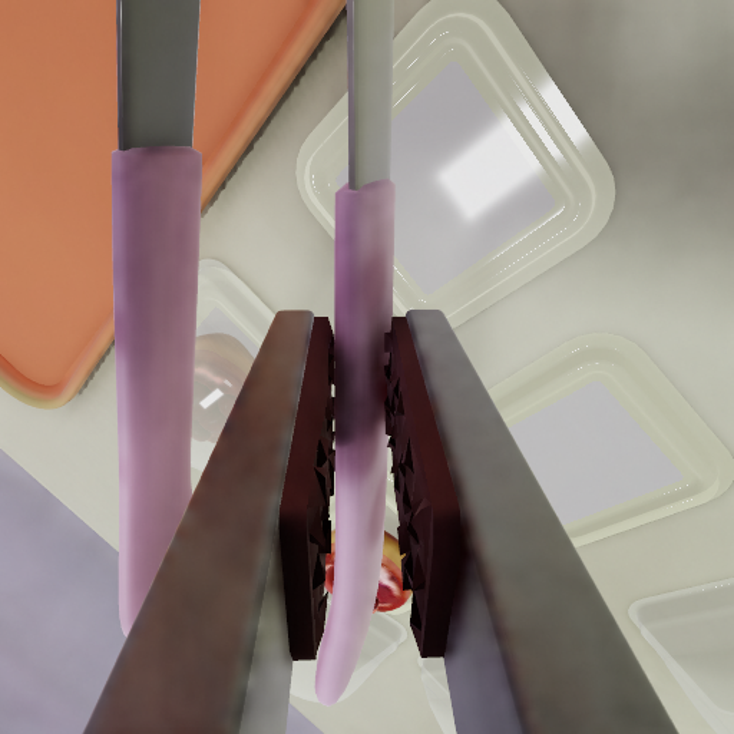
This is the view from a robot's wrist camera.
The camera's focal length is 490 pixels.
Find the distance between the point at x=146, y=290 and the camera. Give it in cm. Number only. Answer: 7.2
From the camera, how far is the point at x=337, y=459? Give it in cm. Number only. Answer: 7.0
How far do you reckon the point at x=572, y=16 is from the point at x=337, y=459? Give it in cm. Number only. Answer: 11.0
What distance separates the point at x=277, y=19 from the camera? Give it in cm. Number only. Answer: 12.3
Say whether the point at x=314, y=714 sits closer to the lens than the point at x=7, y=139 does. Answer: no
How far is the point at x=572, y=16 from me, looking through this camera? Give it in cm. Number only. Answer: 10.8
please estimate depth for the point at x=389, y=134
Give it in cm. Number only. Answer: 6.4
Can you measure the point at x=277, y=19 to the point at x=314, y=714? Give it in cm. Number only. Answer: 37.1
